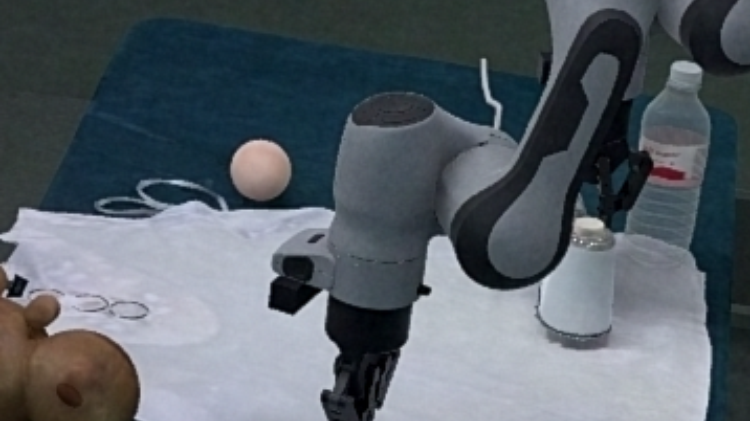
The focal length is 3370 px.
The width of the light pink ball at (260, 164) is 0.06 meters.
